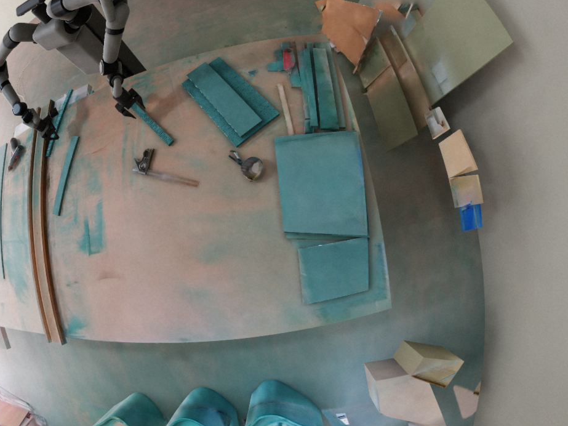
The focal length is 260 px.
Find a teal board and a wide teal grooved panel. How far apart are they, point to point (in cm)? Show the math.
Teal board: pixel (322, 202), depth ≈ 87.1 cm
Wide teal grooved panel: pixel (239, 88), depth ≈ 94.4 cm
Offset in the image plane ≈ 55.5 cm
Depth offset = 94.4 − 87.1 = 7.3 cm
Total distance = √(offset in the image plane² + depth offset²) = √(55.5² + 7.3²) = 56.0 cm
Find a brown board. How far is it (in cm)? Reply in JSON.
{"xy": [356, 21], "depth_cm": 143.2}
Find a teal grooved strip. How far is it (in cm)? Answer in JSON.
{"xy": [137, 109], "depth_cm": 96.5}
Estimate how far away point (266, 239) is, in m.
0.908
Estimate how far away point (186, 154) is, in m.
0.950
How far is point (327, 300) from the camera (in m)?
0.879
